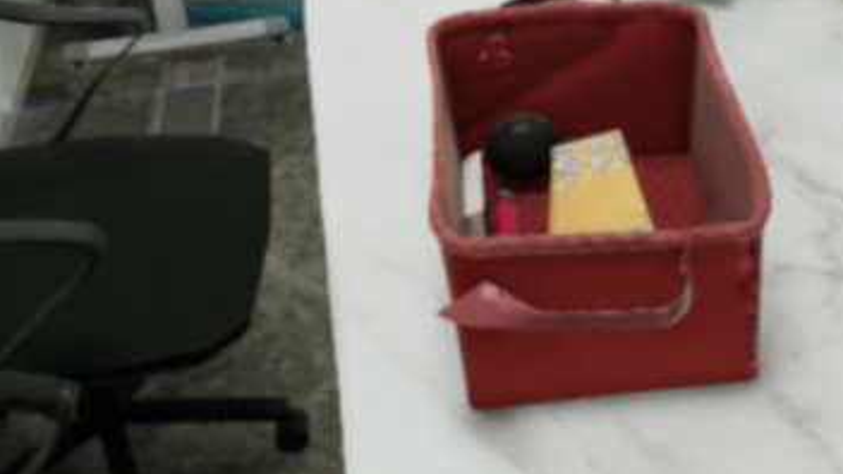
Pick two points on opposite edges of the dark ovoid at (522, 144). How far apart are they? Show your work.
Actual size ≈ 7.0 cm
Opposite edges: (508, 181), (534, 115)
Size in the image = sqrt((534 - 508)^2 + (181 - 115)^2) = 71 px
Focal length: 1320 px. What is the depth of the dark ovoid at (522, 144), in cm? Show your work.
Depth = focal length * actual size / size in the image = 1320 * 7.0 / 71 = 130.1 cm
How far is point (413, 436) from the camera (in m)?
1.03
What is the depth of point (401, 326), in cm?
113.8
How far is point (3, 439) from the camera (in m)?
2.04
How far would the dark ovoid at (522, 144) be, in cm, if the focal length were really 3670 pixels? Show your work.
Depth = focal length * actual size / size in the image = 3670 * 7.0 / 71 = 361.8 cm
